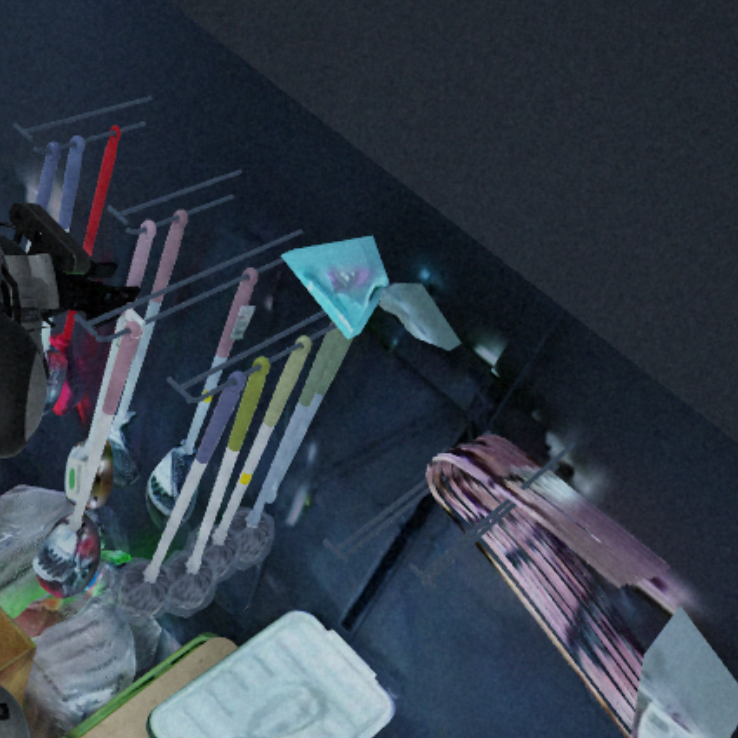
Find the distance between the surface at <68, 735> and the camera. 1.64 meters
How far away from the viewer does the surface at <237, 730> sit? 1.51 meters
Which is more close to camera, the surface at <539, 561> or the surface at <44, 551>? the surface at <539, 561>
